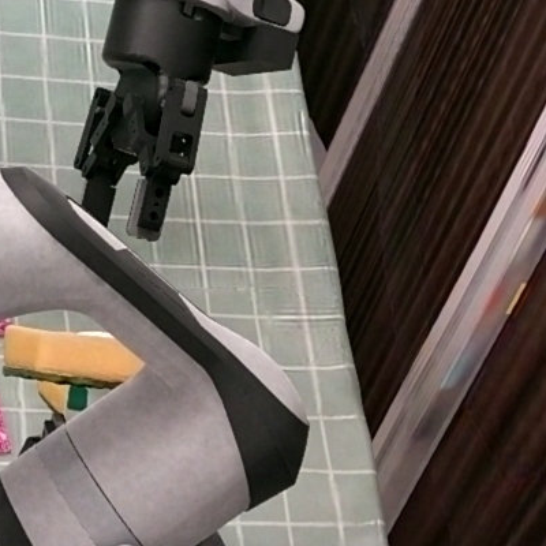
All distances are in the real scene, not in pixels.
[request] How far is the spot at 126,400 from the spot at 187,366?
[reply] 0.06 m.
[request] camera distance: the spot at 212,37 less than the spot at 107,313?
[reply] No.
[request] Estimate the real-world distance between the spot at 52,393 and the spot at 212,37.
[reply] 0.30 m.
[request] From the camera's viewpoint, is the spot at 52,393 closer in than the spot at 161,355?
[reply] No.
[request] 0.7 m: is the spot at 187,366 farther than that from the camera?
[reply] Yes.
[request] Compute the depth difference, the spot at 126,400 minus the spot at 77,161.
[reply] -0.37 m.
